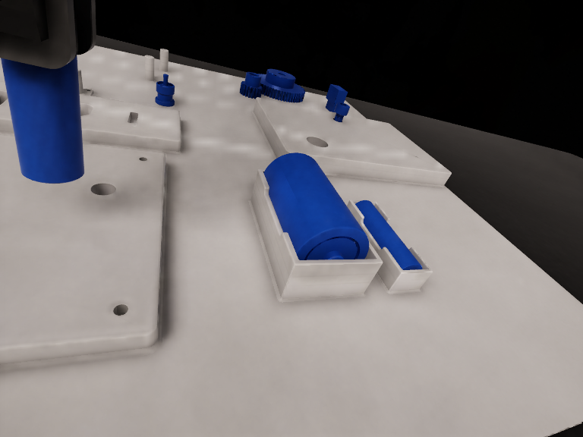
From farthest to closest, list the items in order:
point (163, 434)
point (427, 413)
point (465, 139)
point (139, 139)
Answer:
point (465, 139), point (139, 139), point (427, 413), point (163, 434)

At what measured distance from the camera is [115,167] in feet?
0.470

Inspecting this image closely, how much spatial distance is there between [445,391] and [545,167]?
506 mm

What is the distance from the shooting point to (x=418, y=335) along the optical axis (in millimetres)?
124

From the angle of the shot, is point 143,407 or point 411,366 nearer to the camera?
point 143,407

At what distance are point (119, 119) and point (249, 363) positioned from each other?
161mm

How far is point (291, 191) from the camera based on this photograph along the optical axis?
131 mm

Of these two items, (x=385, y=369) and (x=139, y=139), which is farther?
(x=139, y=139)

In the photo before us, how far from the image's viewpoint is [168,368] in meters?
0.088

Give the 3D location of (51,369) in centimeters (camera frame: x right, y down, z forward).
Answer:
(-6.3, 4.0, 8.0)

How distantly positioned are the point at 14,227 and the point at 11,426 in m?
0.062

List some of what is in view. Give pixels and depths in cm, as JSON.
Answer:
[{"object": "thick blue cylinder", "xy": [296, 192], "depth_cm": 12.9}, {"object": "small blue gear", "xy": [252, 90], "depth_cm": 30.8}, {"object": "small blue stepped cylinder", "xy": [165, 91], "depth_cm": 22.9}, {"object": "large blue gear", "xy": [279, 87], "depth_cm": 33.7}]

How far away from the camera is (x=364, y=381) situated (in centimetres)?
10.1

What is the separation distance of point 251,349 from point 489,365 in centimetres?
9.5

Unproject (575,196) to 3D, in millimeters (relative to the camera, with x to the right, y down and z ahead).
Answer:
(354, -28, 381)

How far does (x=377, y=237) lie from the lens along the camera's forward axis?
0.500 feet

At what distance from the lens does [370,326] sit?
0.395 ft

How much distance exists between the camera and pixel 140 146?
0.579ft
